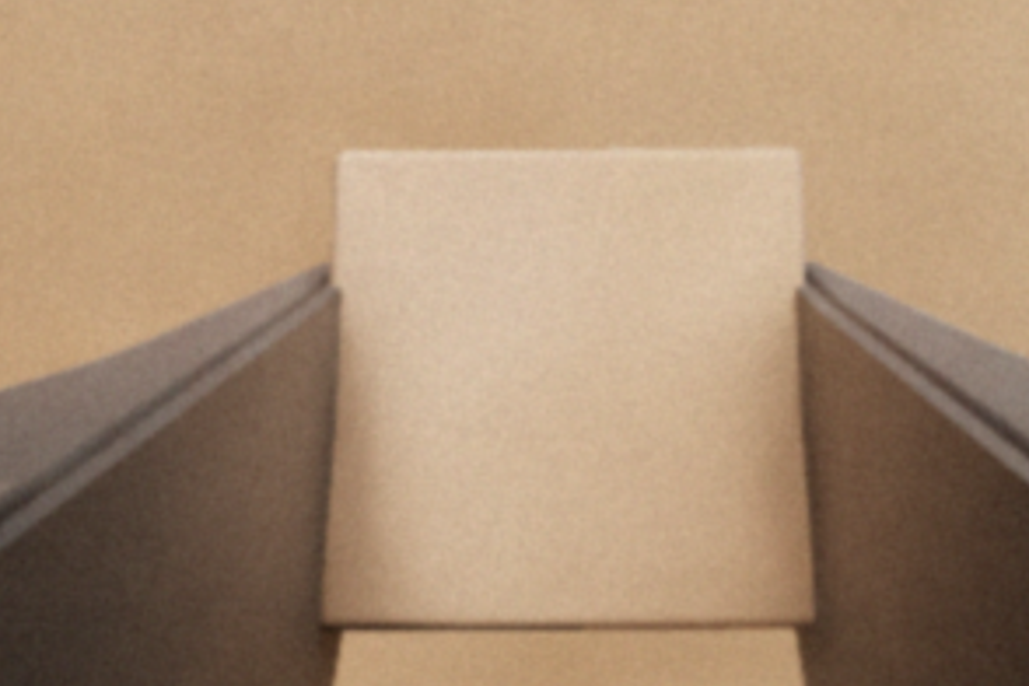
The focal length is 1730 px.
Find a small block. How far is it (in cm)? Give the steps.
Pixel: (645, 418)
Opposite edges: (567, 151), (567, 629)
Apparent span = 629 - 151 = 478 px
True span: about 2.8 cm
Distance = focal length * true span / apparent span = 1730 * 2.8 / 478 = 10.1 cm
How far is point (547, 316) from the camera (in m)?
0.10
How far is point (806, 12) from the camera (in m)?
0.23
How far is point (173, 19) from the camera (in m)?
0.23
